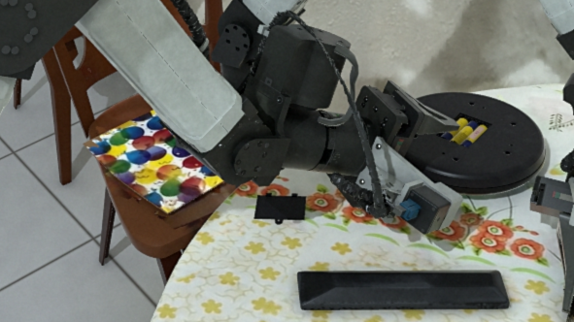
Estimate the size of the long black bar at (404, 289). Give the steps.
True size ≈ 17.5 cm
Opposite edges: (298, 290), (505, 289)
Apparent size = √((505 − 298)² + (290 − 289)²) = 207 px
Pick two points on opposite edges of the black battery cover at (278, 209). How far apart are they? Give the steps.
True size ≈ 5.1 cm
Opposite edges: (255, 209), (305, 209)
Apparent size = 305 − 255 = 50 px
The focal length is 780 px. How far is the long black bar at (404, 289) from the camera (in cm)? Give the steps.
Distance = focal length × true size / apparent size = 780 × 17.5 / 207 = 65.9 cm
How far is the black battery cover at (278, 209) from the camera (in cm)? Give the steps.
Distance = focal length × true size / apparent size = 780 × 5.1 / 50 = 79.6 cm
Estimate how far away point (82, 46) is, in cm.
258.2
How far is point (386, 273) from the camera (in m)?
0.689
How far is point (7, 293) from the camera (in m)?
1.689
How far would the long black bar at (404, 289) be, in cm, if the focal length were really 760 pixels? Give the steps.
Distance = focal length × true size / apparent size = 760 × 17.5 / 207 = 64.3 cm
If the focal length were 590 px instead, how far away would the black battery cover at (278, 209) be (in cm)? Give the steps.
Distance = focal length × true size / apparent size = 590 × 5.1 / 50 = 60.2 cm
